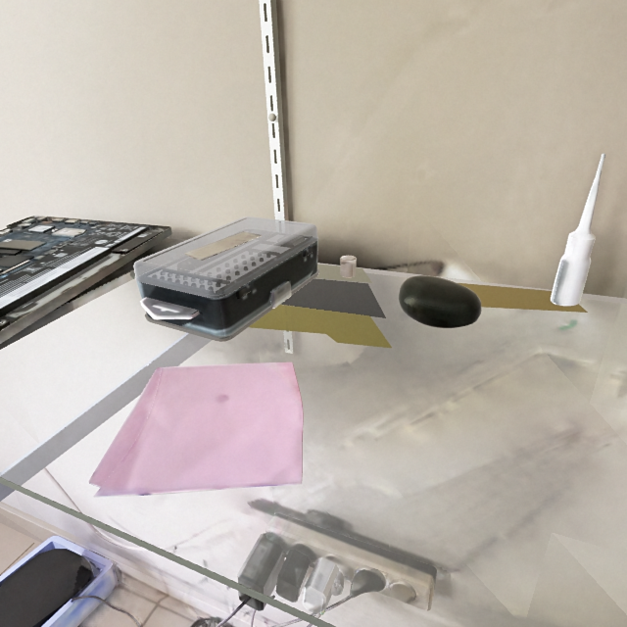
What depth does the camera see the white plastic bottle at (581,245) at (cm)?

35.5 cm

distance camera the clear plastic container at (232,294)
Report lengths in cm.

33.9 cm

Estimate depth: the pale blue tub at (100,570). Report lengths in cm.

105.9 cm

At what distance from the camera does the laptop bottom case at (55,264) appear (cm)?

45.0 cm

